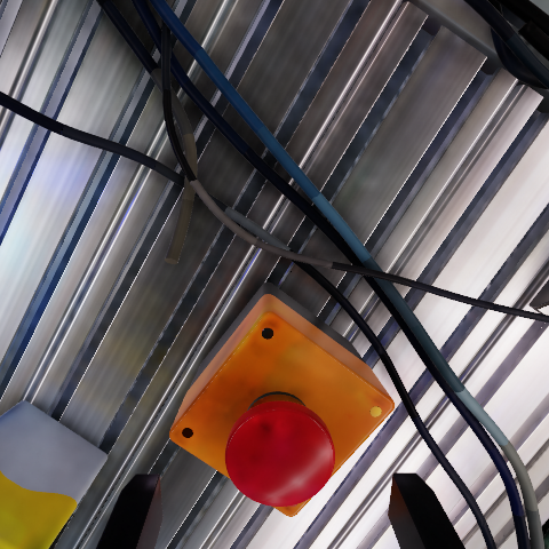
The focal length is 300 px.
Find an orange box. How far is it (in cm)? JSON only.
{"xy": [297, 432], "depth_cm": 10.3}
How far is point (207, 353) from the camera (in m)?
0.192
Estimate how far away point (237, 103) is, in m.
0.152
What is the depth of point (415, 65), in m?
0.166
